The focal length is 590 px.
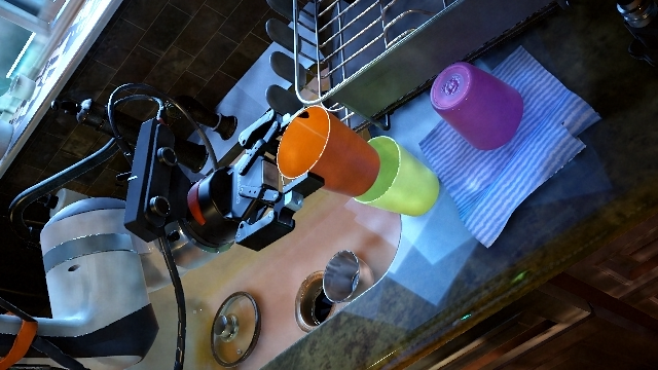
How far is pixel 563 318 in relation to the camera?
67.8 centimetres

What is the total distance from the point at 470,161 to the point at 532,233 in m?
0.11

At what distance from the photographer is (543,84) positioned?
0.60 meters

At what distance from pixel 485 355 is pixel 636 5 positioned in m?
0.47

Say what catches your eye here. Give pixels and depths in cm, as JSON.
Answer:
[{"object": "orange plastic cup", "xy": [299, 147], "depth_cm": 60.4}, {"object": "blue striped dish cloth", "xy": [484, 187], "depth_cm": 61.5}, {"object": "metal container", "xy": [343, 279], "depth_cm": 103.4}]

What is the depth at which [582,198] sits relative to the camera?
0.54 m

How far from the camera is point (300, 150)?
605 millimetres

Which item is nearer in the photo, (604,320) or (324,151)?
(324,151)

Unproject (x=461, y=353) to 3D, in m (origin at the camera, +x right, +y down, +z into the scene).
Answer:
(0.157, 0.200, 0.701)

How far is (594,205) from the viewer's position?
525 millimetres

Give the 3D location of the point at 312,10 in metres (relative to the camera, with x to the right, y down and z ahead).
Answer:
(-0.029, -0.296, 1.001)

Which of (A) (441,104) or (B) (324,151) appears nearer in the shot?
(B) (324,151)

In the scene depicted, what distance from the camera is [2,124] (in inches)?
43.21

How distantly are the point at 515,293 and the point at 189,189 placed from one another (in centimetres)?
35.7

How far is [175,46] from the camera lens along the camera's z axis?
1029 mm

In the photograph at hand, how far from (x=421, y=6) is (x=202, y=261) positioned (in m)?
0.43

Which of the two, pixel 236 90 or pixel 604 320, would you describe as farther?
pixel 236 90

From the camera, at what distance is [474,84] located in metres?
0.57
